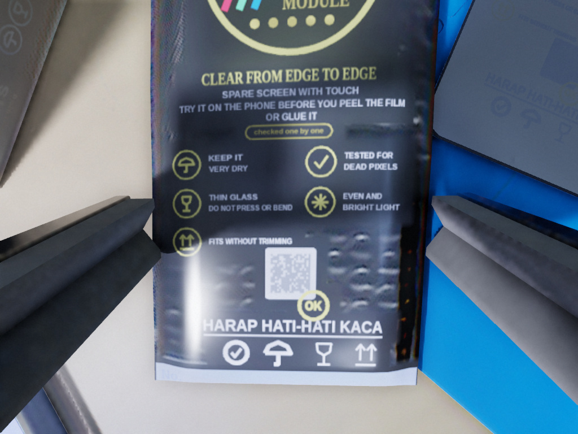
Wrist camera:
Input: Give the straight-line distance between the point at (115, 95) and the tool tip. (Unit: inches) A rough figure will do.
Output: Close to 3 in.
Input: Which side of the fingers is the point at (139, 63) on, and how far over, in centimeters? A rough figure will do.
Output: Best guess: 5 cm left.
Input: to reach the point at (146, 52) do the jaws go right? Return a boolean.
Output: false
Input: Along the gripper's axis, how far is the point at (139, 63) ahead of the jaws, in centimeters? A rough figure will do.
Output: Roughly 1 cm.
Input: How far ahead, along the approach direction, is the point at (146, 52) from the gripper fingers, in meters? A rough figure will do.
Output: I'd say 0.01 m.
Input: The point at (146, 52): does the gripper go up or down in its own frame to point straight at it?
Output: Go up.
